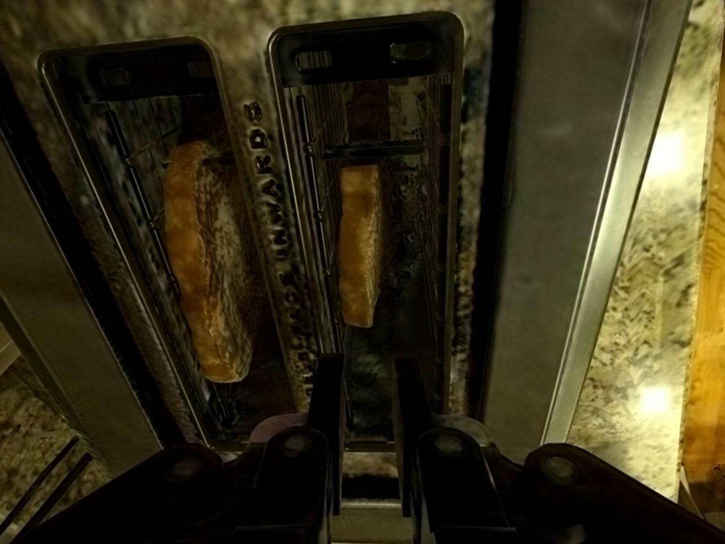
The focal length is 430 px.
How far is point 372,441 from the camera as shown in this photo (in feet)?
0.569

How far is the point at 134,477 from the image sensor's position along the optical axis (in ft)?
0.230

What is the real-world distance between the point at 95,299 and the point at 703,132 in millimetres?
348

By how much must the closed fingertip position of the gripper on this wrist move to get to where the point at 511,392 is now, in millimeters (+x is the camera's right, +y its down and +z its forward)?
(44, 5, 7)

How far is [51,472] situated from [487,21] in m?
0.564

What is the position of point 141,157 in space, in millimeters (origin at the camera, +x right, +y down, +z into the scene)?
(-75, -39, 144)

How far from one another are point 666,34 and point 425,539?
0.326 ft

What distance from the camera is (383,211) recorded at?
0.170m

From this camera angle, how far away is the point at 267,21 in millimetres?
91

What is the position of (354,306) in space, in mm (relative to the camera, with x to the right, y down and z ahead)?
(-3, 13, 163)

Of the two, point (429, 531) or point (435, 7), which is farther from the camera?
point (435, 7)

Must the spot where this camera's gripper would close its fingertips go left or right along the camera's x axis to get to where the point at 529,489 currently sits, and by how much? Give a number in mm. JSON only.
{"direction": "right", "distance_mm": 26}

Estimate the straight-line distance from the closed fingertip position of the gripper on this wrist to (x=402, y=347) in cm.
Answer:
10.6

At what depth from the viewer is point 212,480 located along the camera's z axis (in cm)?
7.1

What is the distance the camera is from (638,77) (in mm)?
84

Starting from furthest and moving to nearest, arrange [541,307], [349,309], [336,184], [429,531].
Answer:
[336,184] → [349,309] → [541,307] → [429,531]

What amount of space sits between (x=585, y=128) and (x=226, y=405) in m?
0.187

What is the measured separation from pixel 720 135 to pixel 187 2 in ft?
4.818

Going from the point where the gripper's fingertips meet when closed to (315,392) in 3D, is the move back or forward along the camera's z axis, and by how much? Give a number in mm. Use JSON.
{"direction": "back", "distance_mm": 26}

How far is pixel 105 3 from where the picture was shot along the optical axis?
3.59 inches

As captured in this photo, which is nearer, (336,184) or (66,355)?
(66,355)

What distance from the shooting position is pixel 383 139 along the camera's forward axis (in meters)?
0.201

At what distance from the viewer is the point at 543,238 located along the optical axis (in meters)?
0.103

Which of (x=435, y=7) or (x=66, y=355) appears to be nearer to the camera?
(x=435, y=7)

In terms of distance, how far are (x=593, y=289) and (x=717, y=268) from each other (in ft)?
5.343

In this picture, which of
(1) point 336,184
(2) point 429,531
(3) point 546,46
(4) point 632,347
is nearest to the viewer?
(2) point 429,531

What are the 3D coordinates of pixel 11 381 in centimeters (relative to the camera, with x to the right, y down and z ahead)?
(-35.3, 11.0, 42.8)
